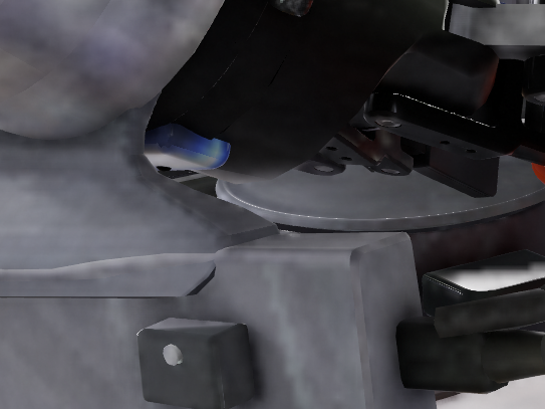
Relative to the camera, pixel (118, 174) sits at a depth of 0.271 meters.
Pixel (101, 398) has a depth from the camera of 0.263 meters.
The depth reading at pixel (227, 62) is 0.276 meters.
